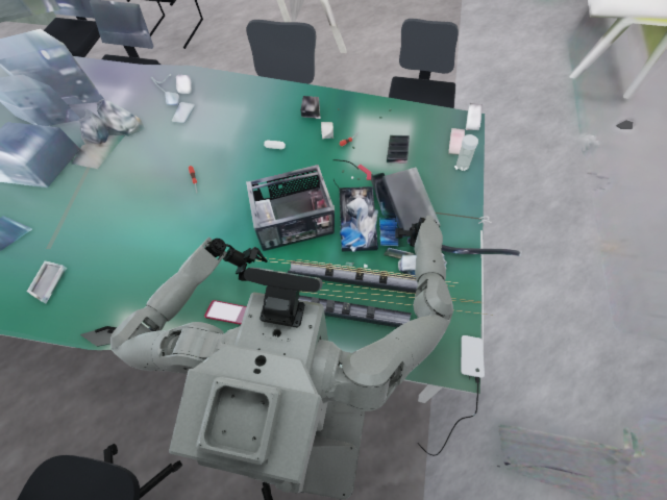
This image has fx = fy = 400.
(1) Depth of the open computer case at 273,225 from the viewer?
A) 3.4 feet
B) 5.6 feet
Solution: B)
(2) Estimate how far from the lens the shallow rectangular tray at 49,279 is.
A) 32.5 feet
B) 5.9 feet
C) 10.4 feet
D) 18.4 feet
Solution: B)
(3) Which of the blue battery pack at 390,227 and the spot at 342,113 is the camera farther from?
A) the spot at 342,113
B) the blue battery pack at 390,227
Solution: A)
